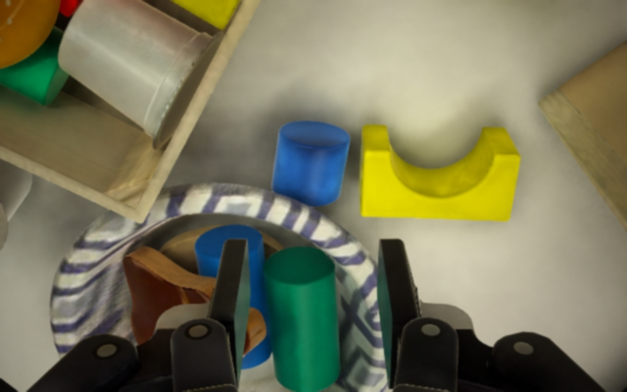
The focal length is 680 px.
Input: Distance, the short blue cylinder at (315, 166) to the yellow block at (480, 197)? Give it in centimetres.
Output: 6.6 centimetres
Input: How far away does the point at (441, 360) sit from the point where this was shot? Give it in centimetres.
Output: 13.8 centimetres
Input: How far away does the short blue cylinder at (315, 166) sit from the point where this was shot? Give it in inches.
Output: 10.6 inches
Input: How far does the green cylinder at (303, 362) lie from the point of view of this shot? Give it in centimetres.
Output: 30.0 centimetres
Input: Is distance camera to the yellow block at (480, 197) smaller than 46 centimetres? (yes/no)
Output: Yes
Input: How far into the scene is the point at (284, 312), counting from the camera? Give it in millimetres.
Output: 290 millimetres
